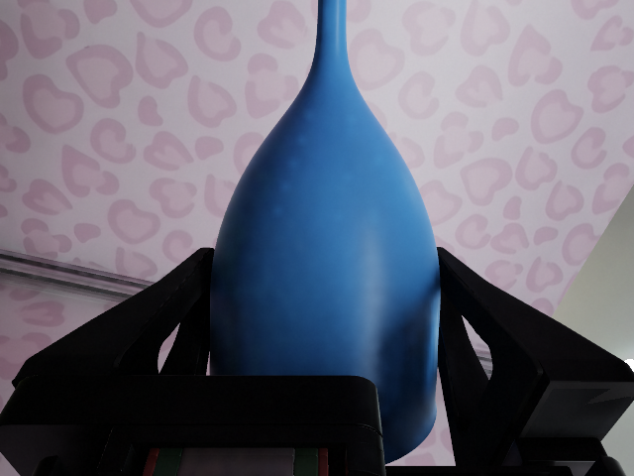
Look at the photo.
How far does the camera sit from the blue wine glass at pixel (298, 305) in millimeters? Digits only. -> 120
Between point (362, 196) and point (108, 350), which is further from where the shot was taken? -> point (362, 196)
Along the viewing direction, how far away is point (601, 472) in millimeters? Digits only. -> 75
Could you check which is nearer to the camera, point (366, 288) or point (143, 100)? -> point (366, 288)
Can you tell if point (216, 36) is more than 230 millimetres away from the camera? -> yes
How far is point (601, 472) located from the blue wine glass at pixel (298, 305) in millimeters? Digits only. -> 72
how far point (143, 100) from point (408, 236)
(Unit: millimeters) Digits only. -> 533
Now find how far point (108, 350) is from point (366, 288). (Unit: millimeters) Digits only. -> 63
